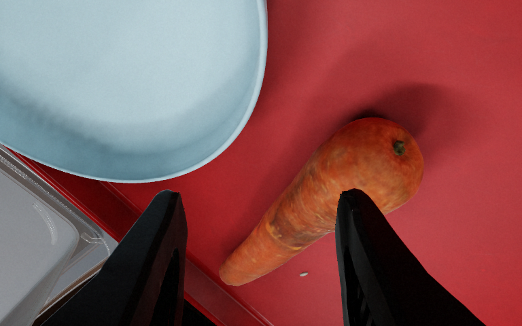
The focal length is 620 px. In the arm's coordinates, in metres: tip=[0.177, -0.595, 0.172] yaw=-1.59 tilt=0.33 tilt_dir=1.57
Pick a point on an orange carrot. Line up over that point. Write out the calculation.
Orange carrot: pixel (396, 172)
Spot straight below the gripper: (357, 1)
Gap right in the picture: about 0.025 m
Gap up in the picture: about -0.044 m
Picture right, in the arm's axes = (cos(yaw), sin(yaw)) = (cos(-1.59), sin(-1.59)) = (-0.019, -1.000)
Picture up, in the arm's axes = (-sin(yaw), cos(yaw)) = (1.000, -0.019)
Move = gap right * picture right + gap up * picture up = 0.025 * (-0.019, -1.000) + (-0.044) * (1.000, -0.019) = (-0.044, -0.024) m
Target = tip + move = (0.177, -0.595) + (-0.044, -0.024) = (0.133, -0.619) m
Length of the move = sqrt((-0.044)^2 + (-0.024)^2) = 0.050 m
Lined up to begin with (within 0.02 m)? 0.050 >= 0.02, so no
